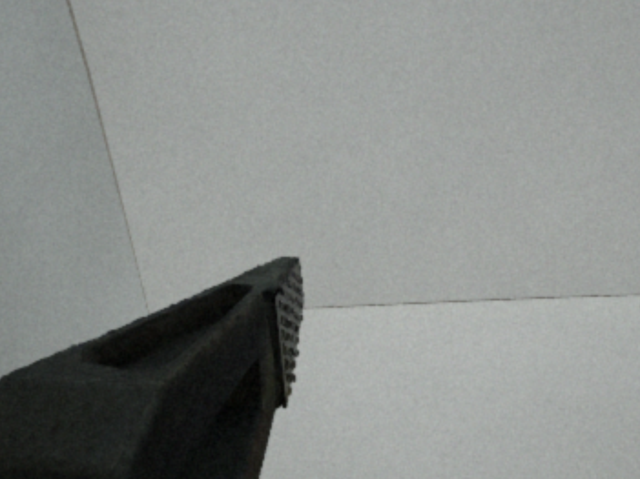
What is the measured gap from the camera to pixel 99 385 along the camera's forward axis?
9.3 centimetres

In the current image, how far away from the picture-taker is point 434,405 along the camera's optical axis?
60.2 centimetres

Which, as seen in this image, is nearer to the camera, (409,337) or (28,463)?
(28,463)

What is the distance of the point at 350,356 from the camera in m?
0.66

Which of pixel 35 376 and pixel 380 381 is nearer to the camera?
pixel 35 376

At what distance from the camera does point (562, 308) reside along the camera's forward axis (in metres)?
0.67

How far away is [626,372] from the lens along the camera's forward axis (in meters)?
0.60

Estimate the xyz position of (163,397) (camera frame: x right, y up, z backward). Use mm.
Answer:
(-18, -19, -92)

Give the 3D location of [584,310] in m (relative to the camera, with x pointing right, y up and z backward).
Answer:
(0.243, -0.066, -0.666)

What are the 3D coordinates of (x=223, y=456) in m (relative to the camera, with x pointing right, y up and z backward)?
(-0.015, -0.036, -0.127)

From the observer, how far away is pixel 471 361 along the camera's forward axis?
634 millimetres

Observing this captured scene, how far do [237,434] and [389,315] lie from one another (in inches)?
22.28

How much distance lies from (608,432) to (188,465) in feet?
1.68

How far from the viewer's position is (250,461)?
127 millimetres

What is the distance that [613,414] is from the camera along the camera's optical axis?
1.882 feet

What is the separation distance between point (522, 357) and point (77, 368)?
22.74 inches

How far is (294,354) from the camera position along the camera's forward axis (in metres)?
0.15

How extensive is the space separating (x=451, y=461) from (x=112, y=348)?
19.36 inches

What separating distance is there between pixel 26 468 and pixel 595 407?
56.8 cm

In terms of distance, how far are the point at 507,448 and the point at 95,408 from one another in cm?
52.0

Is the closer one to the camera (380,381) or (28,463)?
(28,463)
